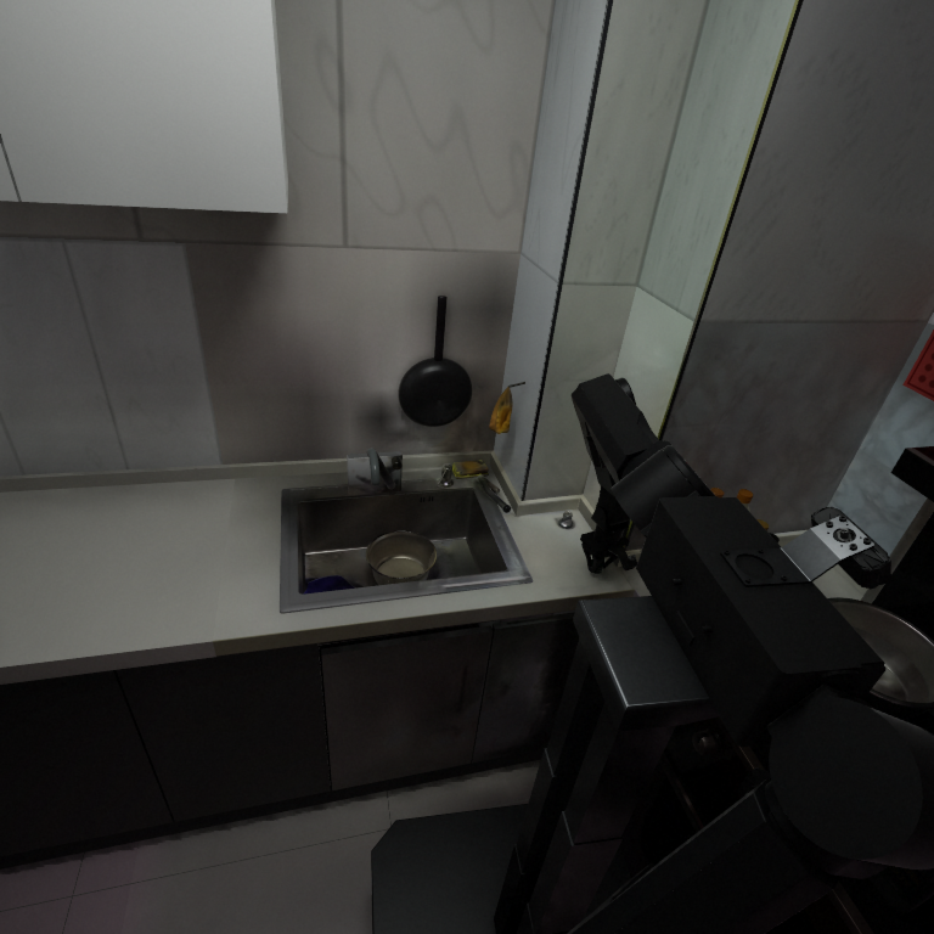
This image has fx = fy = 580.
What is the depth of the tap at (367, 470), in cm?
159.2
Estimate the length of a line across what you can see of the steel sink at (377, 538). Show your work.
Physical span ≈ 58.7 cm
Opposite edges: (281, 551), (505, 523)
Apparent span = √((505 - 281)² + (551 - 523)²) = 226 px
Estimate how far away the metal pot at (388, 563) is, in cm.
162.4
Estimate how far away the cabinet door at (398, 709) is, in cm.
149.7
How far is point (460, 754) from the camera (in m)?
1.68
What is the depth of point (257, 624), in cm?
122.8
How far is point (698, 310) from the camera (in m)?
1.13
